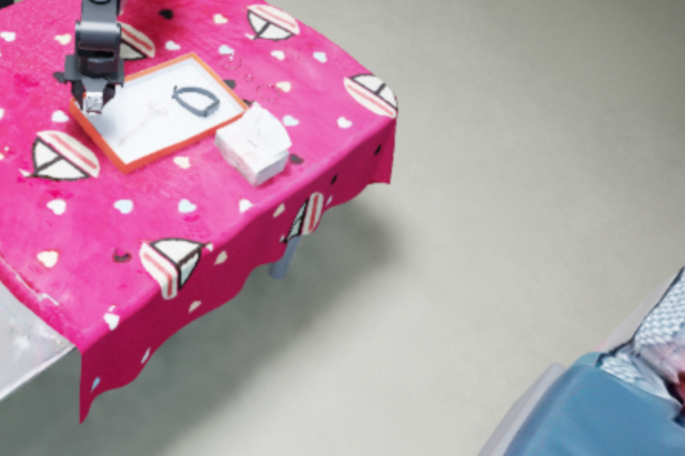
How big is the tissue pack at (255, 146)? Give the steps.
Actual span: about 12.4 cm
Endpoints: (229, 164), (284, 127)
Apparent span = sqrt((284 - 229)^2 + (164 - 127)^2) = 66 px
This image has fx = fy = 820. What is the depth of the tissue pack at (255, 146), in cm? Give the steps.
Depth = focal length * actual span / apparent span = 820 * 12.4 / 66 = 154.1 cm
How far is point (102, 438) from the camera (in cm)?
185.2
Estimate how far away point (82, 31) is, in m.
1.339
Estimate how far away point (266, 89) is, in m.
1.738
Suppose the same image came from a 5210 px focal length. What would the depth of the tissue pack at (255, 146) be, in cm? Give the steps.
Depth = focal length * actual span / apparent span = 5210 * 12.4 / 66 = 978.8 cm
